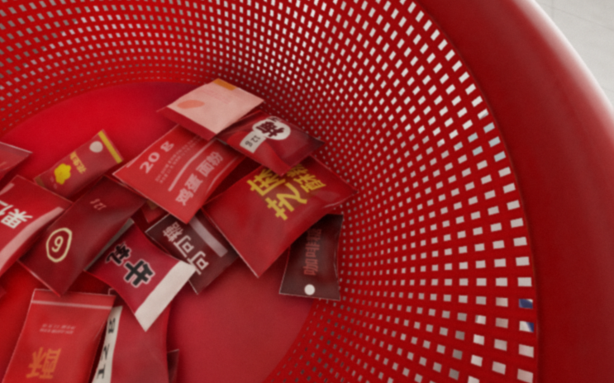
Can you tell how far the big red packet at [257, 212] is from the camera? around 14.6 cm
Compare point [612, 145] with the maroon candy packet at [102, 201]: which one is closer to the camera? point [612, 145]
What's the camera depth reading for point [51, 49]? around 16.7 cm
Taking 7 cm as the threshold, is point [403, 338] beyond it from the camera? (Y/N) Y
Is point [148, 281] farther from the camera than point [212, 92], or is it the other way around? point [212, 92]
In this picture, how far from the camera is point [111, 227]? around 13.6 cm
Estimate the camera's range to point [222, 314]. around 14.2 cm
